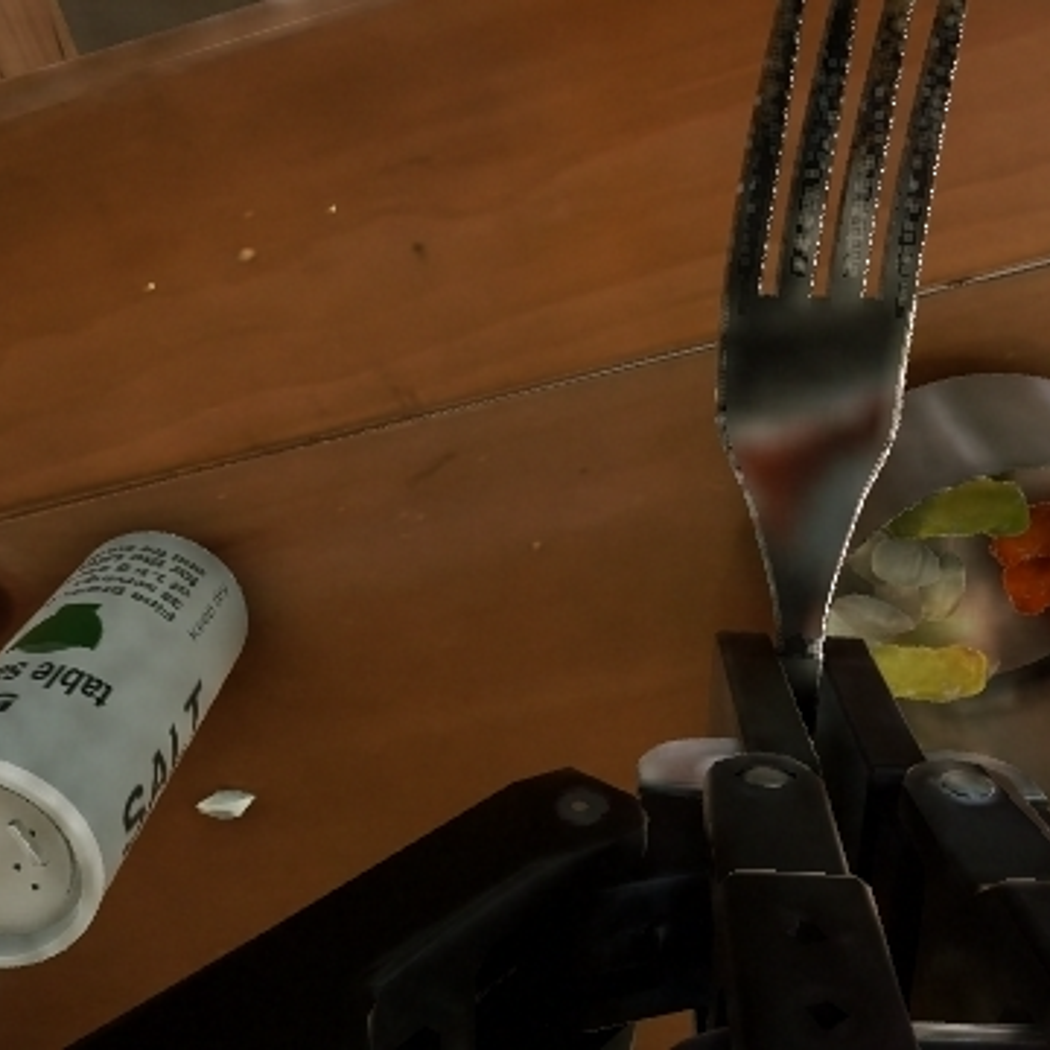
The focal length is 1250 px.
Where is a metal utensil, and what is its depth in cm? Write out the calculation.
Pixel: (823, 453)
Opposite edges: (717, 343), (906, 374)
Apparent size = sqrt((906 - 717)^2 + (374 - 343)^2) = 192 px
Physical size: about 2.3 cm
Depth = focal length * physical size / apparent size = 1250 * 2.3 / 192 = 15.0 cm
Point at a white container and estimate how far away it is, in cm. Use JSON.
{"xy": [36, 861], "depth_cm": 20.6}
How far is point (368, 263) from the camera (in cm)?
26.0
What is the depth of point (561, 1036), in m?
0.12
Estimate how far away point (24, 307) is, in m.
0.27
